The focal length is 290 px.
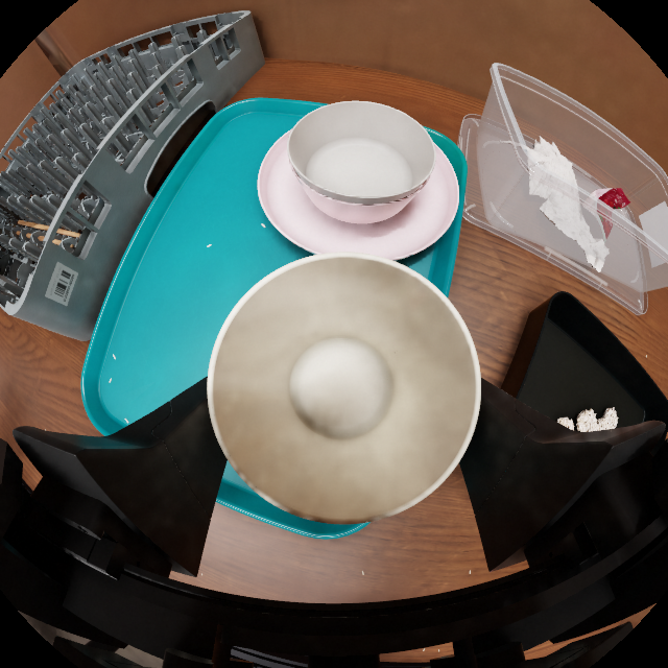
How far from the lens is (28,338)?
236mm

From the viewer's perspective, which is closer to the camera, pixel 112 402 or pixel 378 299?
pixel 378 299

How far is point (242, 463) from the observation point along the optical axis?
2.84 inches

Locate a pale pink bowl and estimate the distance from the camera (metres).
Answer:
(343, 213), 0.214 metres

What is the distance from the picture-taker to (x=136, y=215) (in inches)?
9.37

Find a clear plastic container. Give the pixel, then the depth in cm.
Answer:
(631, 304), 23.2 cm

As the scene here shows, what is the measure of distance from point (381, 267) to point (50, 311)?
0.275 metres

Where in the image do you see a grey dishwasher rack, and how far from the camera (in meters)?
[73,273], 0.182 meters

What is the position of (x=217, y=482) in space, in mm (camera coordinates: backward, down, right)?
(-77, 47, -36)

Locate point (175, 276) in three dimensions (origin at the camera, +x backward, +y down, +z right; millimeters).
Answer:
(-239, -54, -148)

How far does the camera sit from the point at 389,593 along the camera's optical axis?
190 mm

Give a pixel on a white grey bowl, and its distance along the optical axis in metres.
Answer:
[328, 154], 0.242 metres

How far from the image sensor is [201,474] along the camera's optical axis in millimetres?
69

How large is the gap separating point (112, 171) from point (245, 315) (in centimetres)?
25.5

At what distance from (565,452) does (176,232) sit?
316mm

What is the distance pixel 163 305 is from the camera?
0.769ft

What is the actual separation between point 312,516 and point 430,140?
0.847 ft

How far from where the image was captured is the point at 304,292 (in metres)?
0.096

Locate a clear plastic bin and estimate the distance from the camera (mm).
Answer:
(529, 213), 198 mm

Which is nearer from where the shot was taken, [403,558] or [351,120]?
[403,558]

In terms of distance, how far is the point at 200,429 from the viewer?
0.070 m
